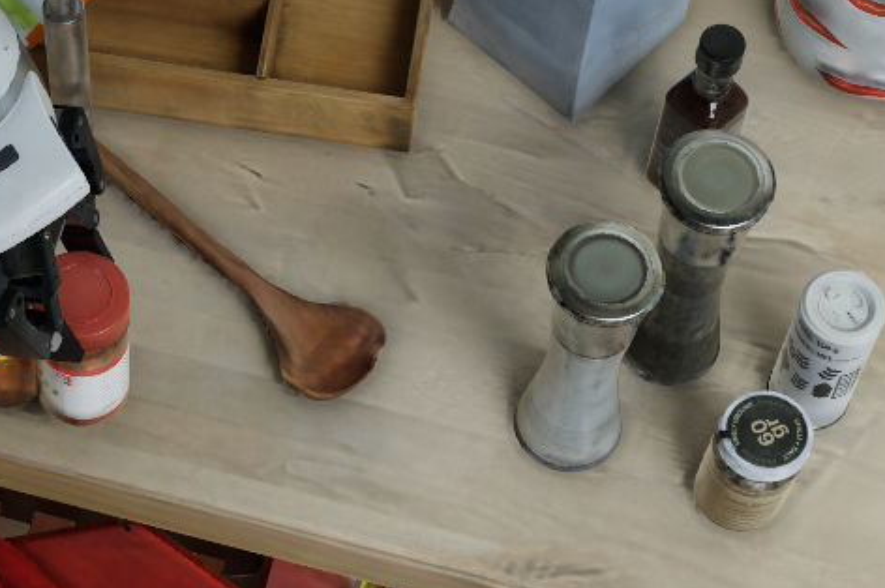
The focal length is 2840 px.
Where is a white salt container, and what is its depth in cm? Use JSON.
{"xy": [850, 304], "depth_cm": 164.3}
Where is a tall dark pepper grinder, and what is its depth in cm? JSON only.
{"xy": [681, 324], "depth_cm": 168.8}
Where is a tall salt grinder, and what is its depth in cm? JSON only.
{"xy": [572, 435], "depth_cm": 168.2}
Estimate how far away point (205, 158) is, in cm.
179.4
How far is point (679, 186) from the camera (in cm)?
157.6
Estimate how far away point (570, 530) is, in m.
1.698
